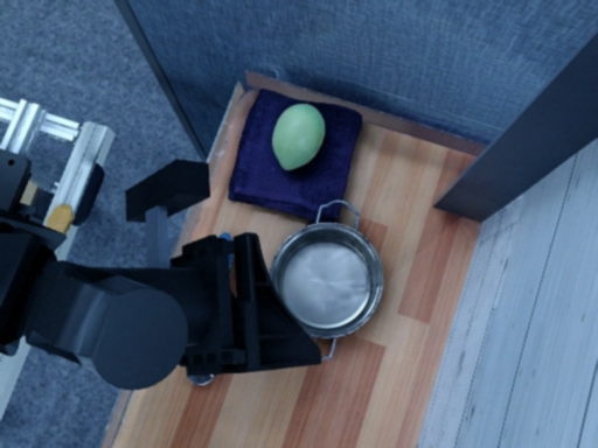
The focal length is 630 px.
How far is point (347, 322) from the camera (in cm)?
56.7
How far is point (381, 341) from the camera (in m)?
0.566
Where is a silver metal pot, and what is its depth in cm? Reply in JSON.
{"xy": [333, 275], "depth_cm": 57.6}
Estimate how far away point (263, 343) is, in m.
0.472
